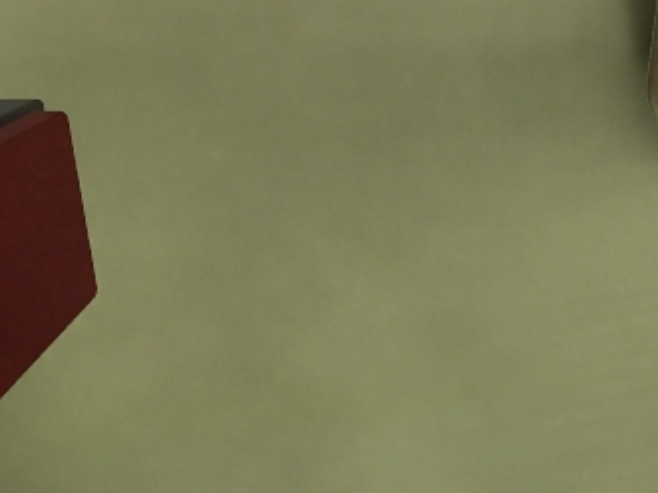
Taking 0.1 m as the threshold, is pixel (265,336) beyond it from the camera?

yes

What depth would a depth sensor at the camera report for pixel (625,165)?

0.199 m

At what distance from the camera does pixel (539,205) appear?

0.204 m

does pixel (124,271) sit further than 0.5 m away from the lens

no

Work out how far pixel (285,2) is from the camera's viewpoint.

0.191 m

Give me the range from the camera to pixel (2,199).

0.083 m

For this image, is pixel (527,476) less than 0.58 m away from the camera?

yes

